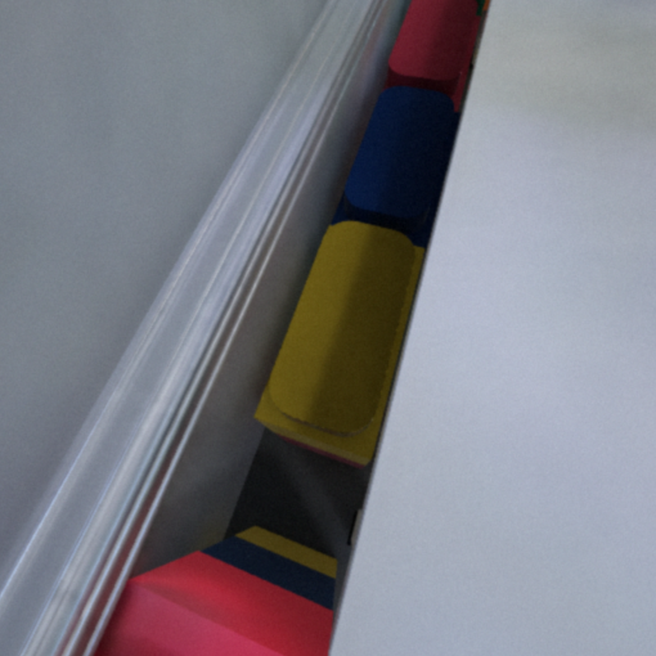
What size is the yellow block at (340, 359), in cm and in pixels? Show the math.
True span: about 29.8 cm
Edges: (310, 444), (388, 229)
Apparent span = sqrt((388 - 310)^2 + (444 - 229)^2) = 229 px
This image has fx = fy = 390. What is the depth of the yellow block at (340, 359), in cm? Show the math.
Depth = focal length * true span / apparent span = 390 * 29.8 / 229 = 50.8 cm
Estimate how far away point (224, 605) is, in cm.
30.5
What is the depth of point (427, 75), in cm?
69.3
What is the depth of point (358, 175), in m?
0.59
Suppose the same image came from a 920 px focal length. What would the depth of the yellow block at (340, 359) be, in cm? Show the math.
Depth = focal length * true span / apparent span = 920 * 29.8 / 229 = 119.7 cm
